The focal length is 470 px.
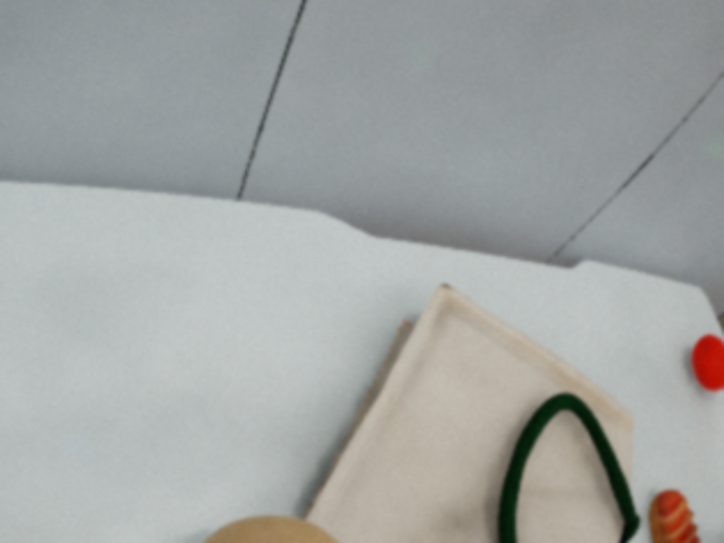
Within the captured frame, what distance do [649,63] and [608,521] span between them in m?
0.387

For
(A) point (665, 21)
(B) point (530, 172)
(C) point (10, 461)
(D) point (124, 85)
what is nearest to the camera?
(C) point (10, 461)

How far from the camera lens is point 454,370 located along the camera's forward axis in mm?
321

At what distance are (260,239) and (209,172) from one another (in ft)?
0.237

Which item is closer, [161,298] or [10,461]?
[10,461]

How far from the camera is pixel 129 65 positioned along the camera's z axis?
0.280 metres

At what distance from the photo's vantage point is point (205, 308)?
33.0 cm

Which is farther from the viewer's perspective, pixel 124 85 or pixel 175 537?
pixel 124 85

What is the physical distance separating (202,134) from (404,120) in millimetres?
163

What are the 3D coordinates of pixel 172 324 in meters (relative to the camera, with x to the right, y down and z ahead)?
(-0.132, 0.036, 0.311)

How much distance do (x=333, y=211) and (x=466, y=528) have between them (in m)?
0.304

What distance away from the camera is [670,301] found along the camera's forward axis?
0.677 metres

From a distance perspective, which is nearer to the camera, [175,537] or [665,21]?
[175,537]

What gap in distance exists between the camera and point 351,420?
327 millimetres

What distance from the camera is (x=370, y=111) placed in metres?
0.364

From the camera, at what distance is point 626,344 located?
54.0 centimetres

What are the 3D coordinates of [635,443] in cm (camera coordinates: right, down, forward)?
(31.2, 18.1, 44.6)

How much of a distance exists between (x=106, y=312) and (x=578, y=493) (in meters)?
0.373

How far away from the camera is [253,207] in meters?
0.408

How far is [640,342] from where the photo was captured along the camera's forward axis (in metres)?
0.560

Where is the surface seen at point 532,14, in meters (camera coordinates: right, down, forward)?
(0.134, -0.192, 0.309)

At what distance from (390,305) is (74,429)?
0.268m

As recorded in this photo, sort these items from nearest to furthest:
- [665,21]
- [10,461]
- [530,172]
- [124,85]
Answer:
[10,461] → [124,85] → [665,21] → [530,172]
